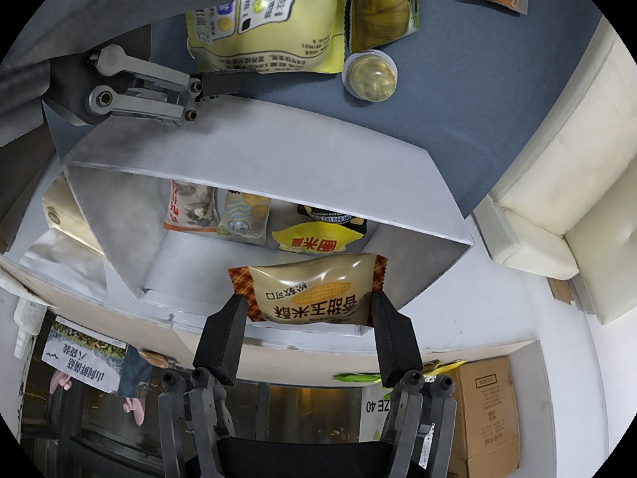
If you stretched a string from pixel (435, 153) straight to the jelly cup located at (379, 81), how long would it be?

It's about 0.117 meters.

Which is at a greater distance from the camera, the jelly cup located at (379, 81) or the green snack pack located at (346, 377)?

It's the green snack pack.

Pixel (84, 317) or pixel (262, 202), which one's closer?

Pixel (262, 202) is in front.

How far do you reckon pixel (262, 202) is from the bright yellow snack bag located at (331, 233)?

I get 0.080 meters.

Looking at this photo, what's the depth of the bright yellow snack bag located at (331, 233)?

Looks like 0.268 meters.

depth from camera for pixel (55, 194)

Around 0.181 meters.

